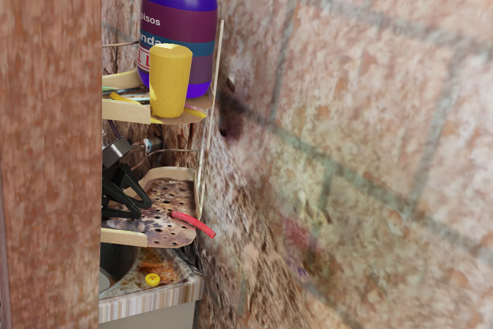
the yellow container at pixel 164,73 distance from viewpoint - 31.4 inches.
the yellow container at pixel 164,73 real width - 2.3 inches.
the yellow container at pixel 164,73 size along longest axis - 4.2 inches.
